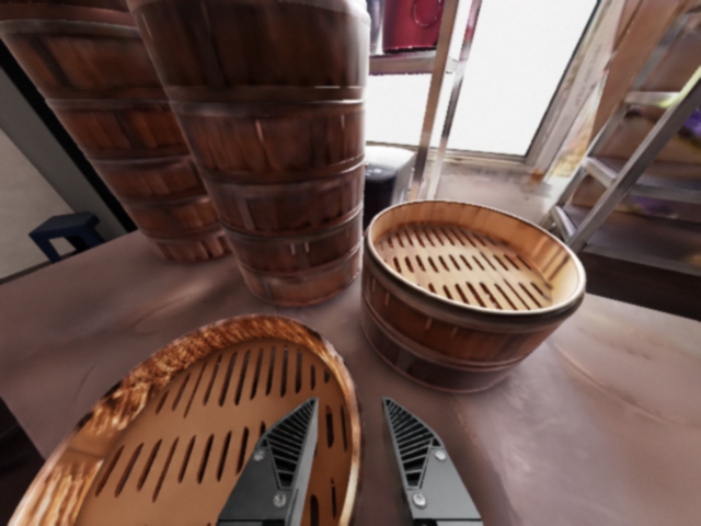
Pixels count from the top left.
- how far is it the steel shelf rack @ <628, 230> to the basket @ <502, 338>
- 815 millimetres.
- does the steel shelf rack @ <628, 230> sit closer to the lens than the basket @ <502, 338> does
- Nope.
- The point at <277, 186> — depth?
- 209 millimetres.
- Which sits closer to the camera, the point at <464, 404> or the point at <193, 114>, in this frame?
- The point at <193, 114>.
- need distance the point at <261, 32> to the point at <325, 9>
- 51 millimetres.
